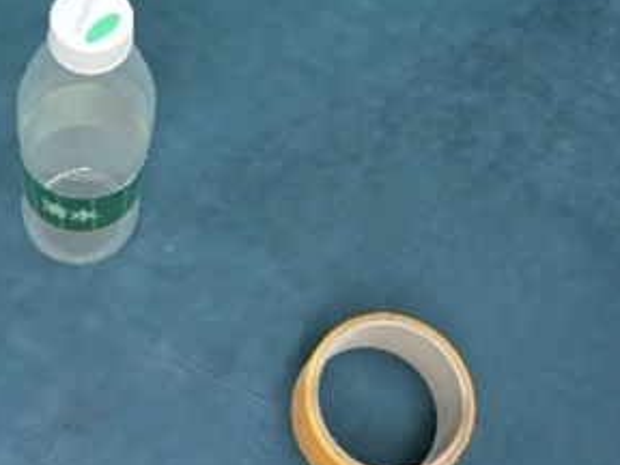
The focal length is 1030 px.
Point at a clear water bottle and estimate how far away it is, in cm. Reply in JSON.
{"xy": [69, 113], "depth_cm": 43.3}
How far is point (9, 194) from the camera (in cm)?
60.4
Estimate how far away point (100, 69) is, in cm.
41.1
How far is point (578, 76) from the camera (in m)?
0.678
